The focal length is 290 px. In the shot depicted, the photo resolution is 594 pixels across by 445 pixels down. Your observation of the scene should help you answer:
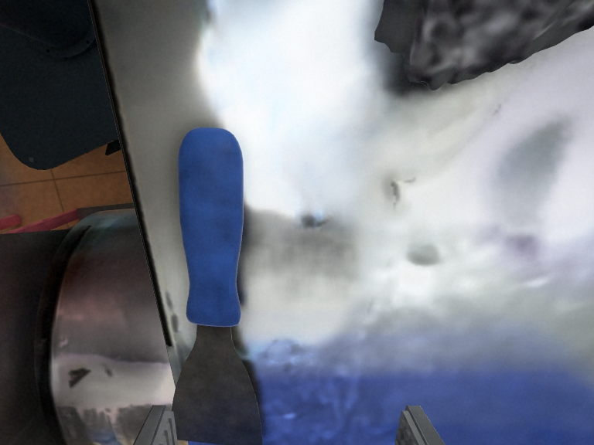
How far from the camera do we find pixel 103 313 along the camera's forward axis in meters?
0.253

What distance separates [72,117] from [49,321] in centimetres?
51.9

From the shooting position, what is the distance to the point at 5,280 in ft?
0.754

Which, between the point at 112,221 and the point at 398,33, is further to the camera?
the point at 112,221

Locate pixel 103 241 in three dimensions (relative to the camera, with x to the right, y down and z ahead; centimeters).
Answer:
(-21.2, 2.1, 28.8)

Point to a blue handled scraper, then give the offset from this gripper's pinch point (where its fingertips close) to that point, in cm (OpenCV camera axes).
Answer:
(218, 380), offset (-4.3, 2.4, 5.6)

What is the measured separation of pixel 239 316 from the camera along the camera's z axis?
0.156 meters

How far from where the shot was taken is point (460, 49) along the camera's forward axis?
0.112 meters

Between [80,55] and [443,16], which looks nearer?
[443,16]

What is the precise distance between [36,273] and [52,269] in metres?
0.013

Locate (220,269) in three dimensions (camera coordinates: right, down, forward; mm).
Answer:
(-40, 24, 142)

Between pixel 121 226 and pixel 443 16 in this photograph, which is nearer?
pixel 443 16

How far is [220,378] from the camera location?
171 mm

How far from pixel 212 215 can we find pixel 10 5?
0.558m

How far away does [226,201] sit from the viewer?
0.433 ft

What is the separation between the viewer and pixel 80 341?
0.247m

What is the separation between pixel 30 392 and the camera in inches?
9.76

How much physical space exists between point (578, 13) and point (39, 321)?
1.343ft
